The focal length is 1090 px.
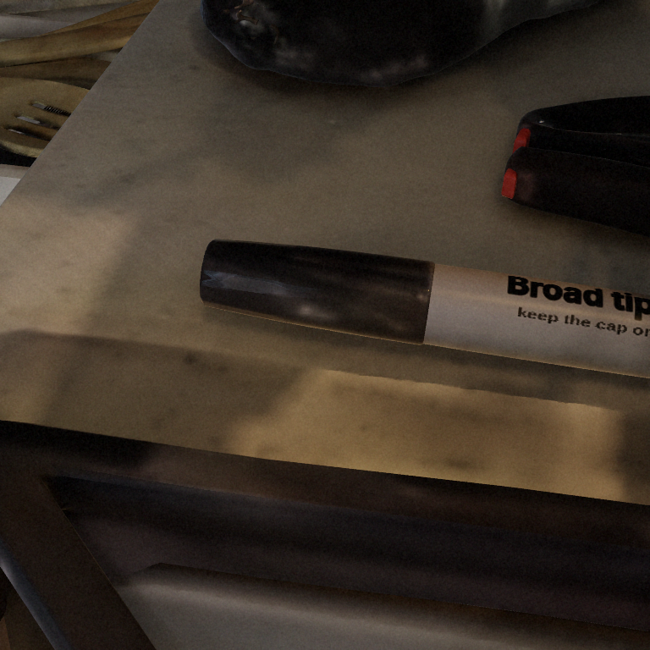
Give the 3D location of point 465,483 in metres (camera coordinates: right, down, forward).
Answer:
(0.022, 0.025, 0.171)

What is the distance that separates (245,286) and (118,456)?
7.5cm

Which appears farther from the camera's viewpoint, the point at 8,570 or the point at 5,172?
the point at 5,172

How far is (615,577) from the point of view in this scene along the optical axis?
16.7 cm

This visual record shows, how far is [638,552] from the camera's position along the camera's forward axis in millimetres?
160

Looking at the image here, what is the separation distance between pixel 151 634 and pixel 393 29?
222mm

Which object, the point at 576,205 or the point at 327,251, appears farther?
the point at 576,205

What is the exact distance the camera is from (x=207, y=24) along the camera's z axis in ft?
1.24

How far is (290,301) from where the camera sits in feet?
0.79

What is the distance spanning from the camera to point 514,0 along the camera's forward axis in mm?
380

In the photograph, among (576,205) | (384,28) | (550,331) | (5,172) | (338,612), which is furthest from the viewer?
(5,172)

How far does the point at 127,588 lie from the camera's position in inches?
7.63

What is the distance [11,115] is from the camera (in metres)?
0.57

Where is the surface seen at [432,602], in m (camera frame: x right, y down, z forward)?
(0.018, 0.048, 0.188)

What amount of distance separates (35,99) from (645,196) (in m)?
0.38

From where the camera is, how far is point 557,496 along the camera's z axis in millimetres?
168

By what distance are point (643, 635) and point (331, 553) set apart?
2.17 inches
